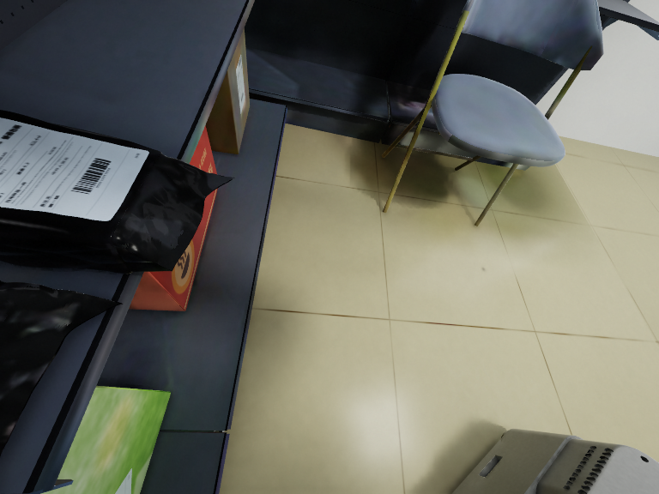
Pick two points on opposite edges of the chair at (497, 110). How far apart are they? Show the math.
Real span ≈ 47.8 cm
Endpoints: (436, 76), (564, 147)
Apparent span = √((564 − 436)² + (147 − 76)²) = 146 px
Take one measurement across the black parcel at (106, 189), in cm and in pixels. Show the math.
Real span ≈ 13.4 cm
Endpoints: (86, 269), (119, 138)
Apparent span = √((119 − 86)² + (269 − 138)²) = 135 px
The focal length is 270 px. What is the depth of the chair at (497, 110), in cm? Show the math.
Distance from the camera = focal length × real span ÷ apparent span = 270 × 47.8 ÷ 146 = 88.4 cm
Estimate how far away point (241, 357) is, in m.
0.663
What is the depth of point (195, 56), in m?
0.453
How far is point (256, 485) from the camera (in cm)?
66.9
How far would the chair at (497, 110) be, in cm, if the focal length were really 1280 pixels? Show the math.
Distance from the camera = focal length × real span ÷ apparent span = 1280 × 47.8 ÷ 146 = 419.1 cm
